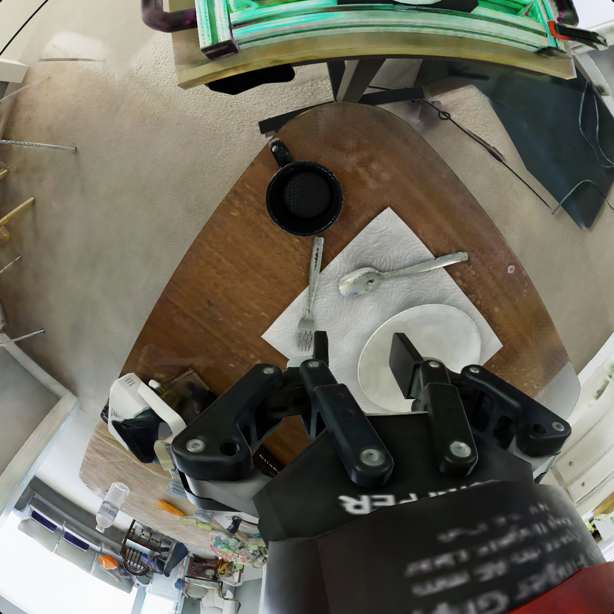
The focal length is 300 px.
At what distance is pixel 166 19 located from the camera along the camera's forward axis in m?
0.21

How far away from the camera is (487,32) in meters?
0.21

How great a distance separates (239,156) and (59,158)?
100.0 centimetres

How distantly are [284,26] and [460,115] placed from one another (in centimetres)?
108.6

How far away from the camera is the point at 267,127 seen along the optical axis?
92.8cm

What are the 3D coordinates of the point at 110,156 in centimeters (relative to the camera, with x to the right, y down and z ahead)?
(-89.8, -68.6, 103.2)

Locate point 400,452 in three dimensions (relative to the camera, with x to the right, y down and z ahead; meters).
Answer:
(0.027, 0.042, 0.077)

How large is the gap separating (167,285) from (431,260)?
41.6 cm

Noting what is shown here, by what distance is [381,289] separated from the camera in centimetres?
44.0

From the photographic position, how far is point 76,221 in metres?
1.16

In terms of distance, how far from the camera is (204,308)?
465 millimetres

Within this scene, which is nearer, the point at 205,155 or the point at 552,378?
the point at 552,378

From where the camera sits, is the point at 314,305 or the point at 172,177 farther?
the point at 172,177

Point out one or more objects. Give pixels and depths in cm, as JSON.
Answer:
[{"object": "water bottle", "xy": [118, 493], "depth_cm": 72.4}, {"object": "silver fork", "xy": [317, 247], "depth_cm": 41.6}, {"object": "black mug", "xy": [291, 203], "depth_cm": 38.7}, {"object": "spoon", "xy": [347, 284], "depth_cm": 42.7}]

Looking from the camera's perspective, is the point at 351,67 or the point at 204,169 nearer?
the point at 351,67

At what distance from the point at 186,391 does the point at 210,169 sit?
36.11 inches

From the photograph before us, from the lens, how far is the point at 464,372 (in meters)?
0.12

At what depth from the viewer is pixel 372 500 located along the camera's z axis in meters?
0.06
